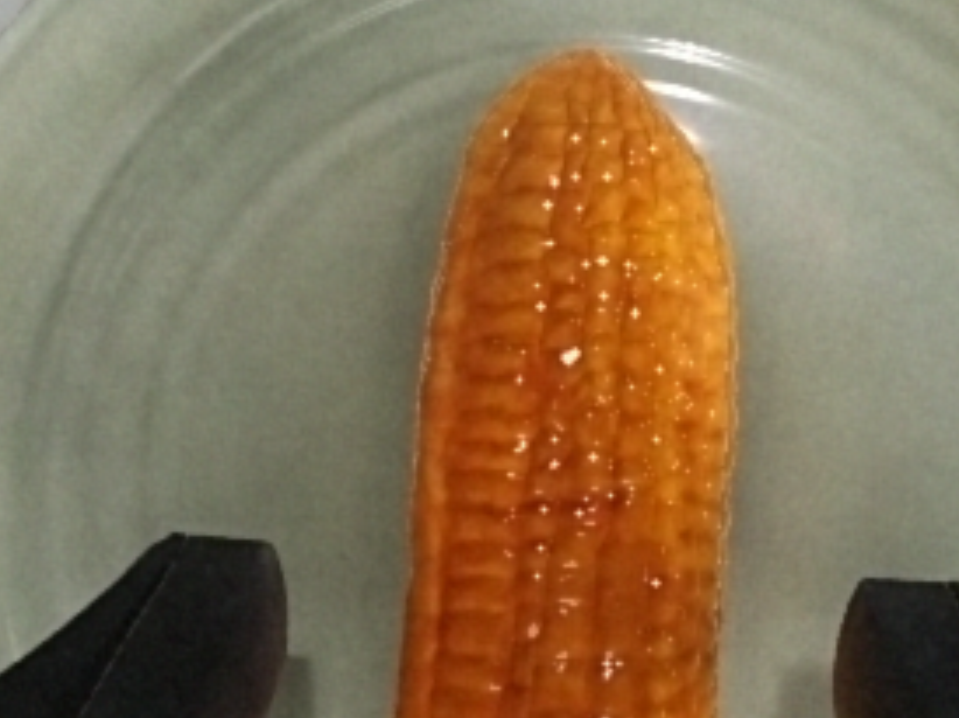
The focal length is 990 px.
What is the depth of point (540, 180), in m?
0.12
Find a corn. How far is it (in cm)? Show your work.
Pixel: (624, 502)
Endpoints: (406, 610), (724, 625)
Size in the image = √((724 - 406)² + (625 - 610)²) = 318 px
Real size ≈ 3.7 cm
Depth = focal length × real size / size in the image = 990 × 3.7 / 318 = 11.5 cm
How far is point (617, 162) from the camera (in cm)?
11.7
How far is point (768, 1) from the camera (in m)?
0.15
